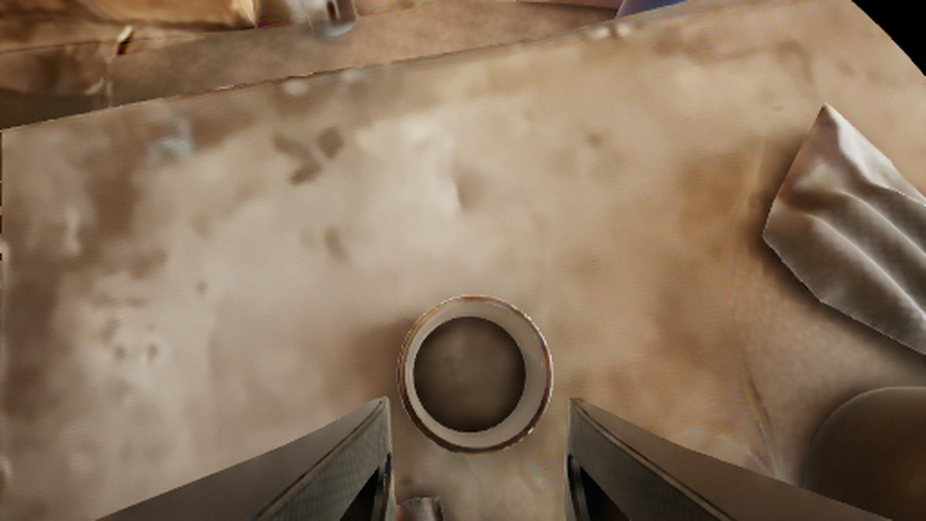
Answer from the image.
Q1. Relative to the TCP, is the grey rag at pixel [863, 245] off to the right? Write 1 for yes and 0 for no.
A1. 1

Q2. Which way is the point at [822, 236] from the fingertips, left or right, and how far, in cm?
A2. right 17.2

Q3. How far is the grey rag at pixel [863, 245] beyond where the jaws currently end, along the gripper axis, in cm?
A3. 13.6

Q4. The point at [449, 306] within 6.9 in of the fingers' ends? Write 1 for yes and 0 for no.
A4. 1

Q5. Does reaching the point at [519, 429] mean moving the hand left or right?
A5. right

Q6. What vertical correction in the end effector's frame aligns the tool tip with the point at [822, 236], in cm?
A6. up 1.4

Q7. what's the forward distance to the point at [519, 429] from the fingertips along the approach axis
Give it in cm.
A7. 6.4

